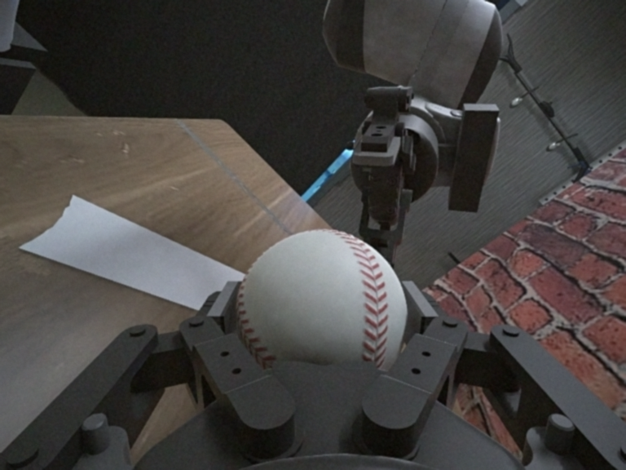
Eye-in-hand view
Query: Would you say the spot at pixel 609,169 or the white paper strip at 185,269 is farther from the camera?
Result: the spot at pixel 609,169
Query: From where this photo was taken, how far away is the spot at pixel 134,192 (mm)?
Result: approximately 371 mm
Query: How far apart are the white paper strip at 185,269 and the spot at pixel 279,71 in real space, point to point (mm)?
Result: approximately 1692 mm
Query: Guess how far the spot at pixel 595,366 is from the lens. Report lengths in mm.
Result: approximately 511 mm
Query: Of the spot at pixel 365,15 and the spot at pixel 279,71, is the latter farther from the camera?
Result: yes
